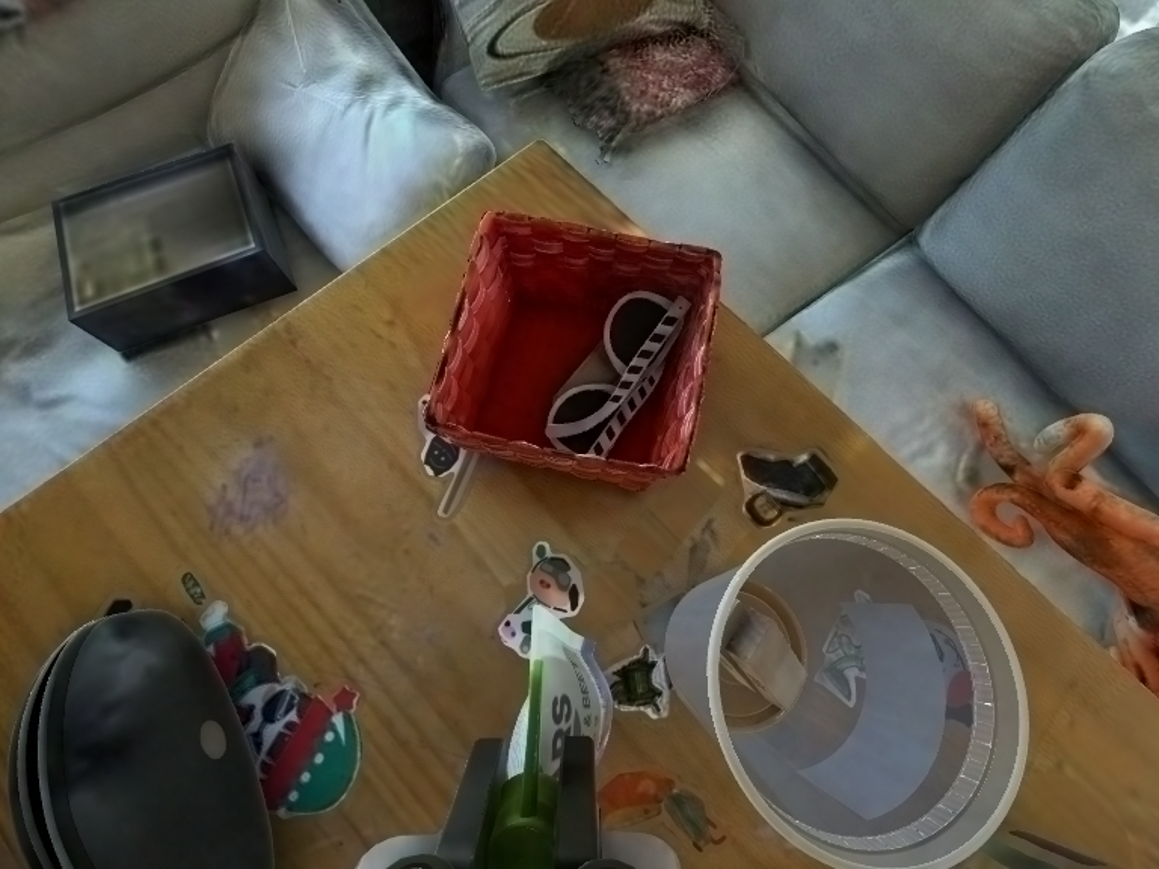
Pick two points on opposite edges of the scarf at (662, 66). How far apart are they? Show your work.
Actual span: about 39.4 cm
Edges: (573, 123), (731, 23)
Apparent span = sqrt((731 - 573)^2 + (123 - 23)^2) = 187 px
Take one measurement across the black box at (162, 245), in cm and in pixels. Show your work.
Actual span: about 28.2 cm
Edges: (138, 172), (190, 327)
Apparent span = sqrt((190 - 138)^2 + (327 - 172)^2) = 163 px
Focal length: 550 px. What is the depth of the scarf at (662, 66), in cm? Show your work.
Depth = focal length * actual span / apparent span = 550 * 39.4 / 187 = 115.9 cm
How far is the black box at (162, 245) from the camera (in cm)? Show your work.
Depth = focal length * actual span / apparent span = 550 * 28.2 / 163 = 95.2 cm
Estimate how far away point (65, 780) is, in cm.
22.1
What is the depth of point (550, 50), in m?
1.035
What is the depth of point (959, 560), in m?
0.354
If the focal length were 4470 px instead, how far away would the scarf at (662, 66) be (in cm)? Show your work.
Depth = focal length * actual span / apparent span = 4470 * 39.4 / 187 = 941.8 cm
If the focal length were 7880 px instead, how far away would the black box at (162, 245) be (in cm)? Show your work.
Depth = focal length * actual span / apparent span = 7880 * 28.2 / 163 = 1363.3 cm
